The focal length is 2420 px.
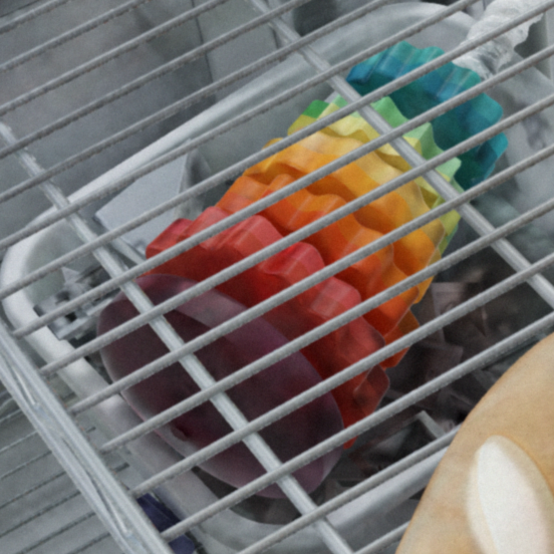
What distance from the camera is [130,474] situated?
1.676m

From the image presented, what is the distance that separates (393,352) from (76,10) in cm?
78.0

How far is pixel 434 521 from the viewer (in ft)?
2.074

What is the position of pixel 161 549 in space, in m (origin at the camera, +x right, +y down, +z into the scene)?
(-0.033, 0.078, 0.695)

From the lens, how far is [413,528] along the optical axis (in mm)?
641

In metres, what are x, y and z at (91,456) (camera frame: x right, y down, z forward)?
(-0.055, 0.054, 0.723)

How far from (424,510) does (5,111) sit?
27.3 centimetres

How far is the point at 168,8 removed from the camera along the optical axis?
1516 millimetres

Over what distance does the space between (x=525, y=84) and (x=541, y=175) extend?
61 mm

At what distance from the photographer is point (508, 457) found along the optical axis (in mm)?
632

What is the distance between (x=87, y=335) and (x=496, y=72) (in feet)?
0.978

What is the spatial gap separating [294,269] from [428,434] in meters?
0.139

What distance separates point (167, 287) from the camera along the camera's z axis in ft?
4.118

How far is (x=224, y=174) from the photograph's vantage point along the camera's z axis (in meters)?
0.806

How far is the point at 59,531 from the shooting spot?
57.81 inches

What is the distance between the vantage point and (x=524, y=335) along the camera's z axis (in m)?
0.737

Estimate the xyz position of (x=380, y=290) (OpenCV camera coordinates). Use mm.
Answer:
(55, 7, 1297)

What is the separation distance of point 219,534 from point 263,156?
50.7 cm
